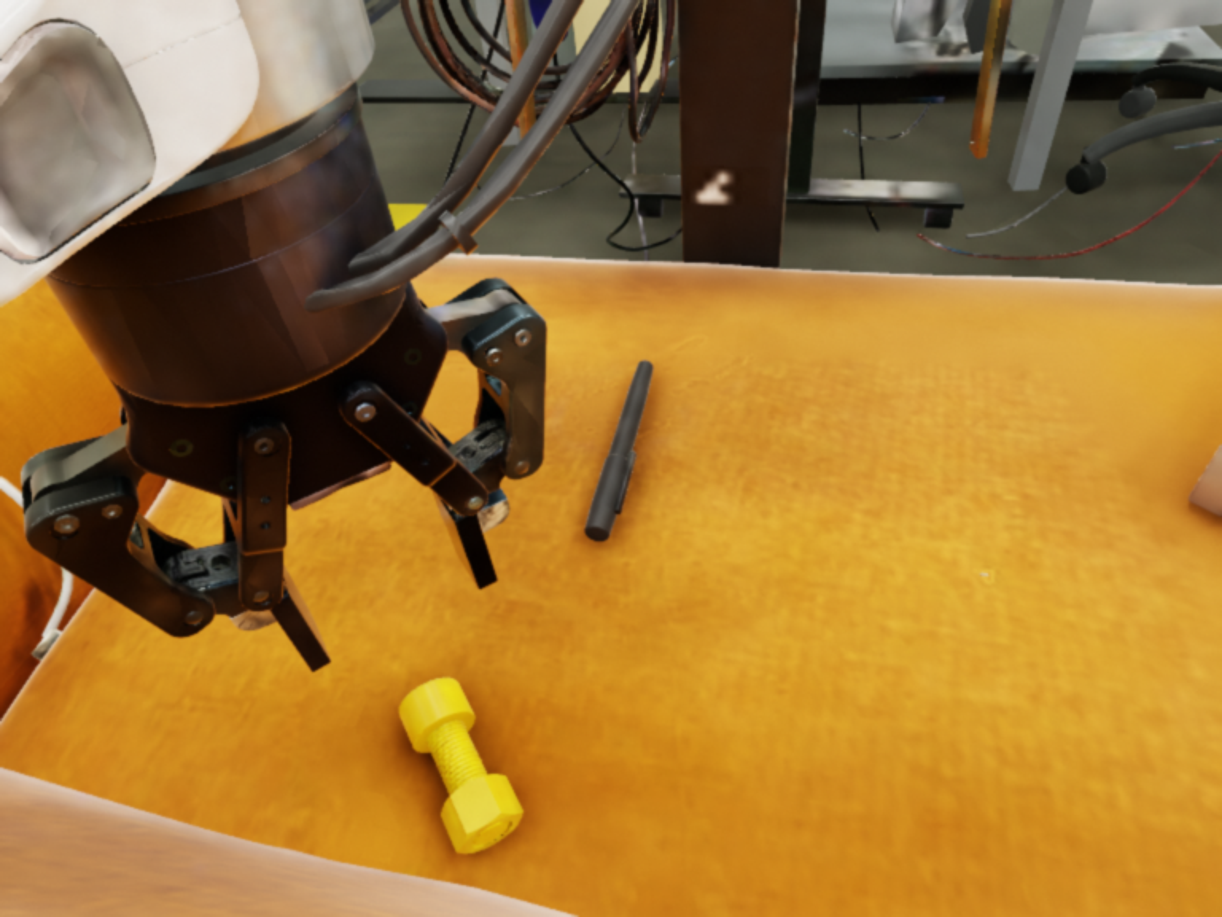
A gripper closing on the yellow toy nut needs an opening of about 0.029 metres.
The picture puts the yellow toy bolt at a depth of 0.344 metres.
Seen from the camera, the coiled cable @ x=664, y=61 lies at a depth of 0.568 metres.
